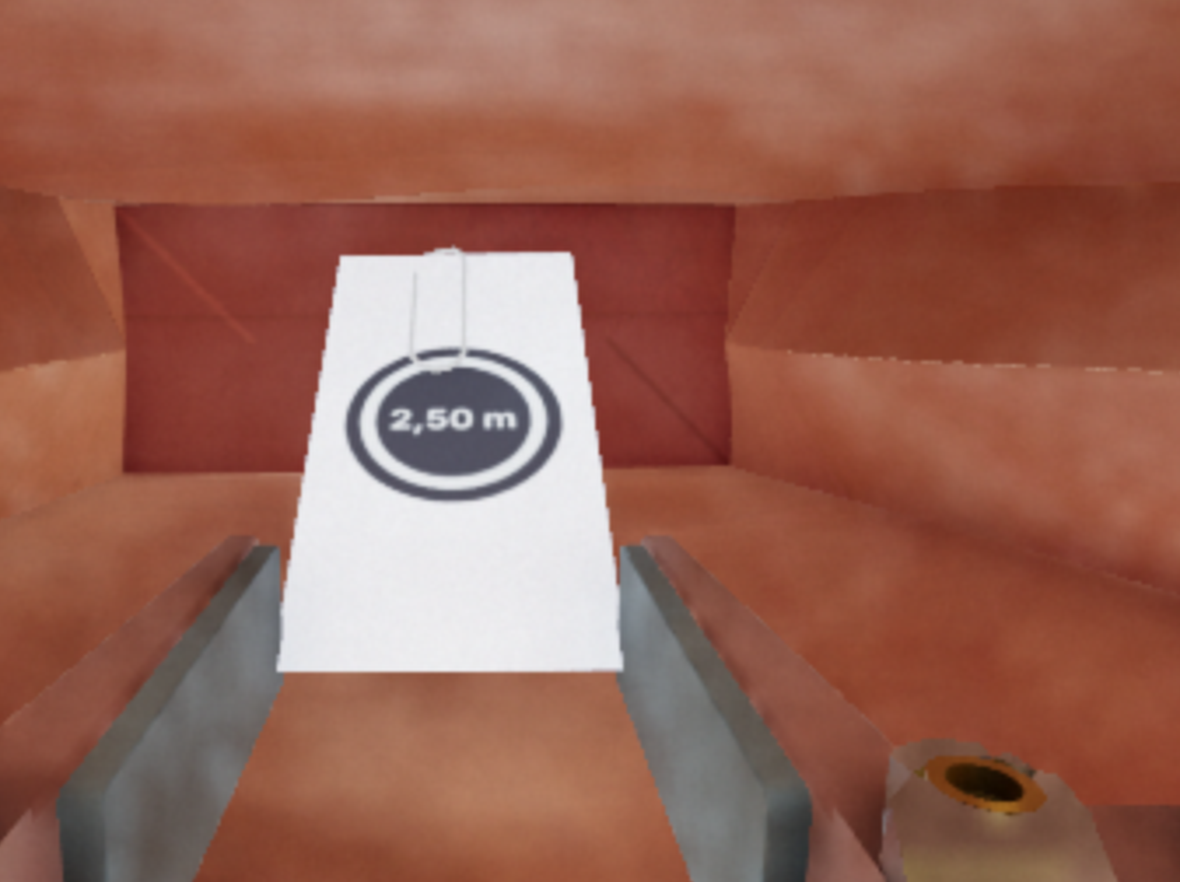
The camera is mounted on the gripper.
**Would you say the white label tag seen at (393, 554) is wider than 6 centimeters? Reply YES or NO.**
NO

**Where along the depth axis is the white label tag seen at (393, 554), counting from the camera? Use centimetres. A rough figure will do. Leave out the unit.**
13

